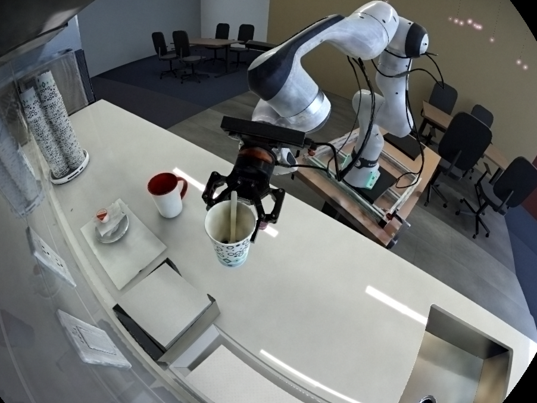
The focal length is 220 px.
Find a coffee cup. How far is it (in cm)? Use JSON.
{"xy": [219, 217], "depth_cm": 39.3}
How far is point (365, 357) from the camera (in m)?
0.380
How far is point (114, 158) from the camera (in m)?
0.825
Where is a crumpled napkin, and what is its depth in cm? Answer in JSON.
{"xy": [117, 217], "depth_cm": 55.1}
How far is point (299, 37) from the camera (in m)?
0.316
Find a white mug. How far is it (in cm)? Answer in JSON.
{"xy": [169, 207], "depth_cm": 59.5}
